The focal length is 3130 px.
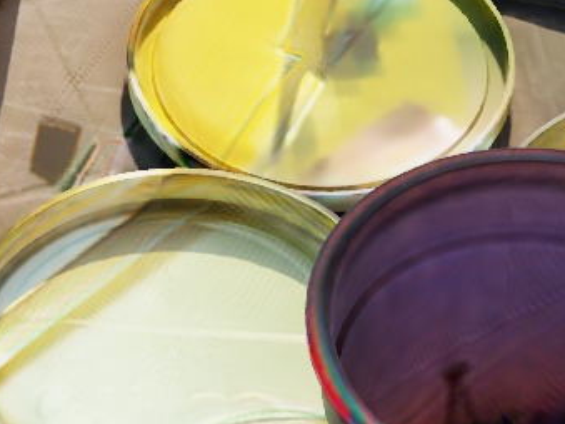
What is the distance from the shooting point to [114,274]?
3.206ft

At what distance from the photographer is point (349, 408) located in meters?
0.751

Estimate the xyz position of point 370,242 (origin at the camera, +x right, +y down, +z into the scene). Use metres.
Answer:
(0.023, 0.008, 0.801)

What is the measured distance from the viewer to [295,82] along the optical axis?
104.1 cm

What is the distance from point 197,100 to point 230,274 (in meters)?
0.079

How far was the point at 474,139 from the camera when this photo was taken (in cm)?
102.5

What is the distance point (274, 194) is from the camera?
99.1cm

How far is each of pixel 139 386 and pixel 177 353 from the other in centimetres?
1.8

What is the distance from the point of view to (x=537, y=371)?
0.858 metres

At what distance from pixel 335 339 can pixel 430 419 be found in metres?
0.075

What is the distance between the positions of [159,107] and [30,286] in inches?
3.58

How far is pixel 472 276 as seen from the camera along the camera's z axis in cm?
83.4

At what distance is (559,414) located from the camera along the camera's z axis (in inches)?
34.11

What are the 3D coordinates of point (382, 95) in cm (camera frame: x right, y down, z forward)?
(3.3, -3.8, 103.7)
